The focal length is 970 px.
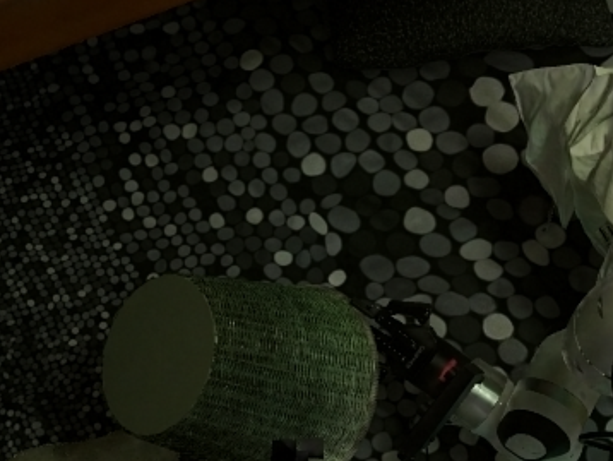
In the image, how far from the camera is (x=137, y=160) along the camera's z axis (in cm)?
159.2

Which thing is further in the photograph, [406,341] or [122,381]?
[406,341]

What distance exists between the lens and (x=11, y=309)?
4.896ft

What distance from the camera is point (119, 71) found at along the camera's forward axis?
65.76 inches

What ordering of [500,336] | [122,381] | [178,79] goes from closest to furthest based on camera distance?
[122,381]
[500,336]
[178,79]

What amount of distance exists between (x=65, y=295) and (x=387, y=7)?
2.271ft

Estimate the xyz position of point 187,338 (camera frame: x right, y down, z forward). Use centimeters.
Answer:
(-13.6, 12.3, 110.9)

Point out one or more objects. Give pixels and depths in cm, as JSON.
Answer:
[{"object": "wicker basket", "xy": [204, 345], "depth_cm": 108.8}]

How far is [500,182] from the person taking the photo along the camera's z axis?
62.25 inches

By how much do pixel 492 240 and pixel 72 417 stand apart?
69.0 centimetres

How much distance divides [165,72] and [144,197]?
0.234 meters

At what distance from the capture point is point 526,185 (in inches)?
61.79

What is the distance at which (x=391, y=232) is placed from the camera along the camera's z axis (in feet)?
5.042

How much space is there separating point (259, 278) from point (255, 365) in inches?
16.16

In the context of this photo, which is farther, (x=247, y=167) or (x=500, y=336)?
(x=247, y=167)

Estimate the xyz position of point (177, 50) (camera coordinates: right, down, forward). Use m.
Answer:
(-0.223, -0.311, 1.688)

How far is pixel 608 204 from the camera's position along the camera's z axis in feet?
3.712

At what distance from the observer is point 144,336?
115.6 centimetres
